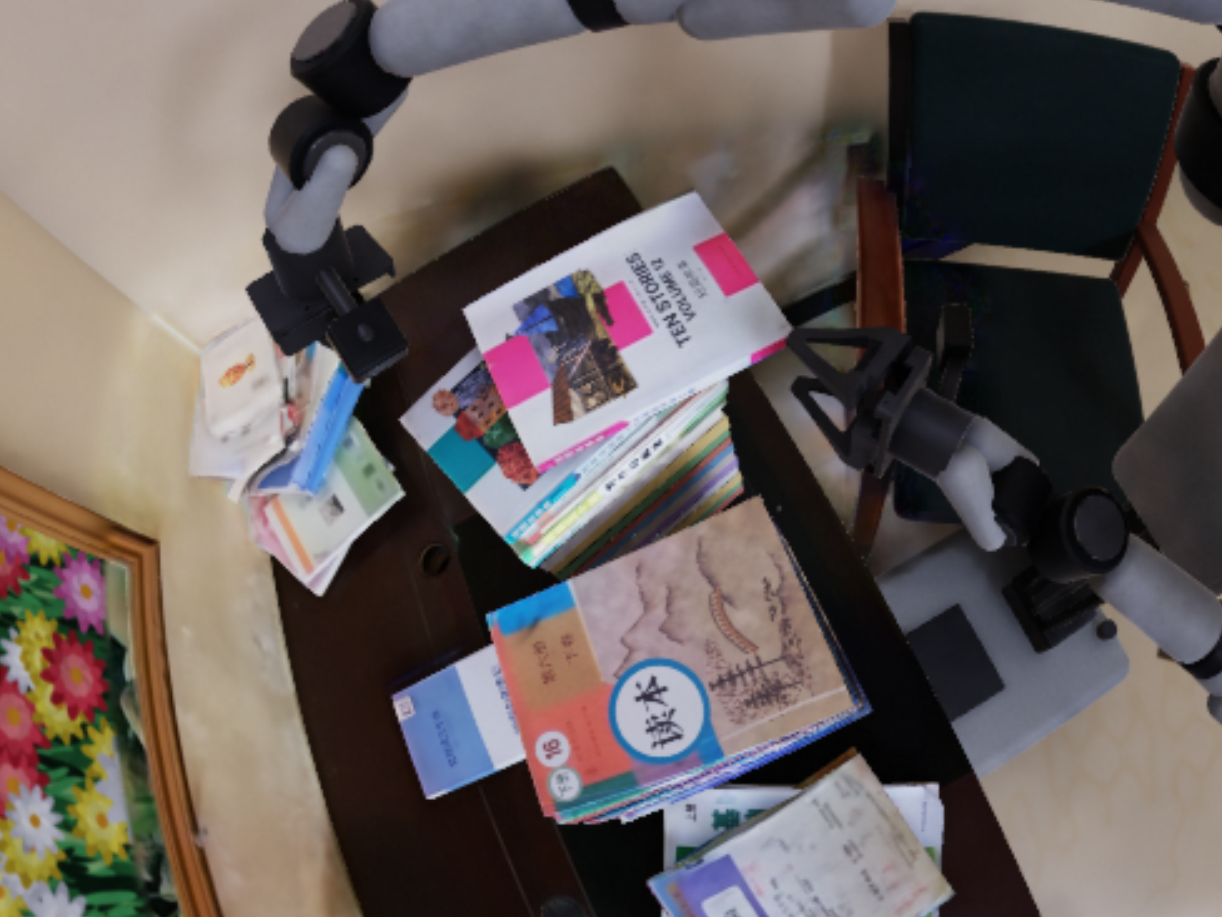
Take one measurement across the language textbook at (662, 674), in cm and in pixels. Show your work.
Actual size ≈ 18.1 cm
Opposite edges: (613, 560), (701, 766)
Apparent size = √((701 - 613)² + (766 - 560)²) = 224 px
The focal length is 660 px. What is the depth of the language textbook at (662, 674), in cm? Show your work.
Depth = focal length × actual size / apparent size = 660 × 18.1 / 224 = 53.3 cm
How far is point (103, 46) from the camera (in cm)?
48.1
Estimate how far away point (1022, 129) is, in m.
0.873
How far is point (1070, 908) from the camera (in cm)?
107.5
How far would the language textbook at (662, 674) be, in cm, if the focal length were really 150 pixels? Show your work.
Depth = focal length × actual size / apparent size = 150 × 18.1 / 224 = 12.1 cm
